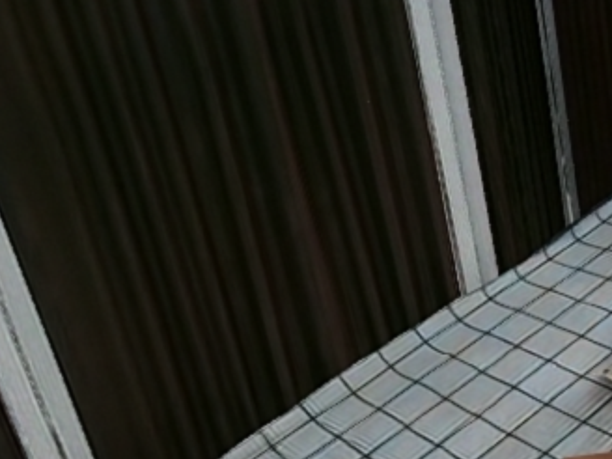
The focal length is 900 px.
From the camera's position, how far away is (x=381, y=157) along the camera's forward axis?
0.950 m

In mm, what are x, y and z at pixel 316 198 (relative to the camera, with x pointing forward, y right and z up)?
(903, 10, 32)

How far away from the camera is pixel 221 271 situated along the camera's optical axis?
846 mm

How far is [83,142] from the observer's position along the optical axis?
2.404 ft

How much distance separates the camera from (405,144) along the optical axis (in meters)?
0.970

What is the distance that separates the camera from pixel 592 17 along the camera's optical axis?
1369 millimetres

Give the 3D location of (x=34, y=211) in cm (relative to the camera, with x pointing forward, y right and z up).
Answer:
(71.8, -21.4, 1.5)

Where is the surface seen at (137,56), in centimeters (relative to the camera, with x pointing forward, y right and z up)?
(74.7, -14.1, 14.5)

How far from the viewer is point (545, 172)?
4.397ft

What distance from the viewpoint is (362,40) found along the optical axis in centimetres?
90.4

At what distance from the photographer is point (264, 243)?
87.1 centimetres

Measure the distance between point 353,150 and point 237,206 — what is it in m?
0.149

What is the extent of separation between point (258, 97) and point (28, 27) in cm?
22.6

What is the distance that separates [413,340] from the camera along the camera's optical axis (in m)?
0.902

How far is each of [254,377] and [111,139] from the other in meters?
0.287
